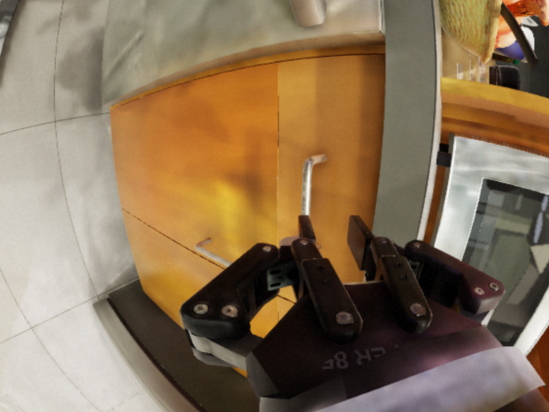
Tell me the distance between the spot at pixel (184,308) and the door near (205,152). Tell me briefly.
29.7 centimetres or so.

Tell me the distance between the spot at pixel (214,131) and the spot at pixel (247,216). Tell me briefly.
12.1 centimetres or so.

Tell me the distance between the spot at pixel (117,262) and the spot at pixel (482,158). Tell me briefly.
102.9 centimetres or so.

Tell me the distance between the spot at pixel (415,331) and the spot at pixel (249,374). Tell me briefly.
5.5 centimetres or so.

Of the door near (205,152) and the spot at pixel (184,308), which lies nearer to the camera? Answer in a sentence.
I'd say the spot at pixel (184,308).

If I'm looking through this camera, how far away is the spot at pixel (117,262)? Answer in a sentence.
I'd estimate 78.3 centimetres.

I'd like the distance from the camera to the spot at pixel (247,216). Tell me briefly.
Depth: 32.5 centimetres.

